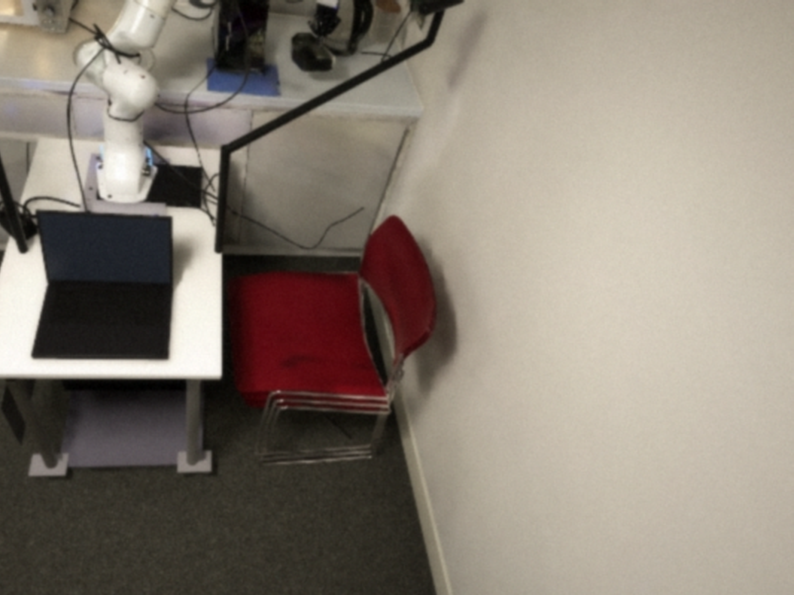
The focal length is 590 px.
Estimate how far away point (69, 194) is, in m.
1.834
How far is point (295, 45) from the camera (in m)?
2.043
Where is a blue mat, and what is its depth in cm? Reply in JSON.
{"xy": [271, 79], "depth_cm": 213.2}
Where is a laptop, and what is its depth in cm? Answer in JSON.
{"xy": [97, 263], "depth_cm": 158.0}
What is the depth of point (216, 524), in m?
2.048
